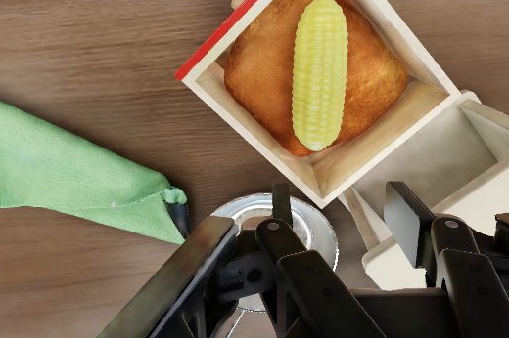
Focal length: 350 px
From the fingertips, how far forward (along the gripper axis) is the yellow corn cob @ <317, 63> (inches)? 1.8 in.
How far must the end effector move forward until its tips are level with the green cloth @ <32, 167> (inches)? 5.1 in.
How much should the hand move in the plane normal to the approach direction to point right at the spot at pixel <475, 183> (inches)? Right by 3.7 in; down by 0.5 in.
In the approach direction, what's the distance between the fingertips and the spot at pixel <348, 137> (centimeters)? 8.6 cm.
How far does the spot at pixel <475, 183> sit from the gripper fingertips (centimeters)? 10.3 cm.
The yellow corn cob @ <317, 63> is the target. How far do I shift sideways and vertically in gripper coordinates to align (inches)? Left by 0.2 in; up by 2.4 in.
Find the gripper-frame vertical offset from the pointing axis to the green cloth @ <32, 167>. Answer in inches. Down by 1.4 in.
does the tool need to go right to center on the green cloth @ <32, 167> No.
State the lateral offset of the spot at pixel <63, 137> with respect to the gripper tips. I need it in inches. Left by 8.1 in.
